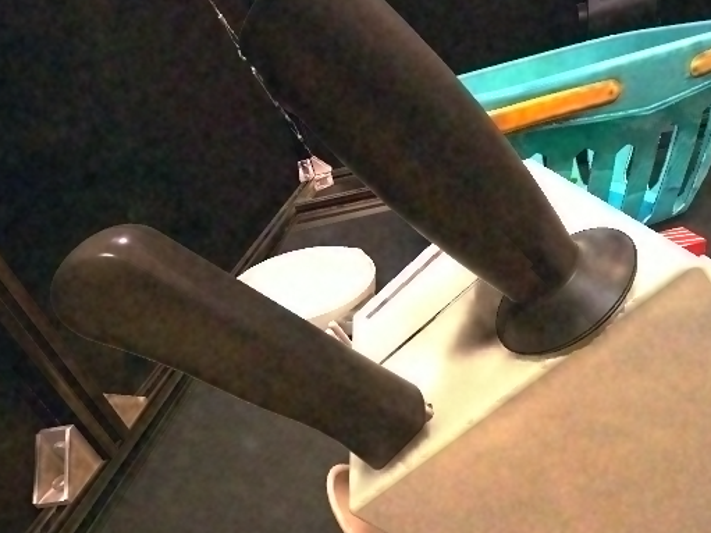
Along whichever side is longest, how long is the toy knife at pixel (202, 317)? Roughly 52 millimeters.
Determine the physical width of the toy knife at pixel (202, 317). Roughly 15 millimeters.
The toy sharpening steel at pixel (292, 39) and the turquoise basket at pixel (557, 98): which one is nearer to the camera? The toy sharpening steel.
